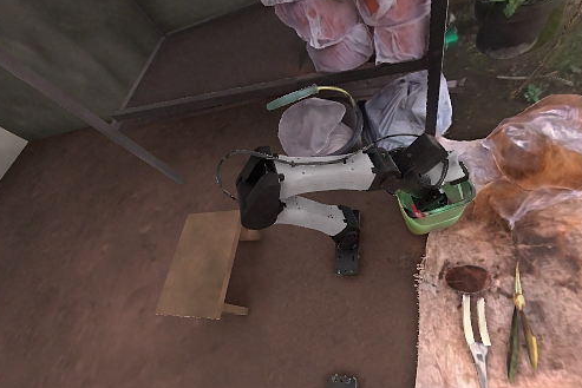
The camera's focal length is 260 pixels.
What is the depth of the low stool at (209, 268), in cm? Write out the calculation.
True span ≈ 29.9 cm
Edges: (200, 317), (220, 211)
Span in pixels = √((220 - 200)² + (317 - 211)²) = 108 px
Depth = focal length × true span / span in pixels = 260 × 29.9 / 108 = 72.0 cm
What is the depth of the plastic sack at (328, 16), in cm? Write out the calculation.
True span ≈ 14.2 cm
Edges: (292, 27), (357, 9)
Span in pixels = √((357 - 292)² + (27 - 9)²) = 67 px
Depth = focal length × true span / span in pixels = 260 × 14.2 / 67 = 55.1 cm
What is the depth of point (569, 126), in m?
0.542
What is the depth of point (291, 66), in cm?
73.1
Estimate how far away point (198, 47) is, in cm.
97.6
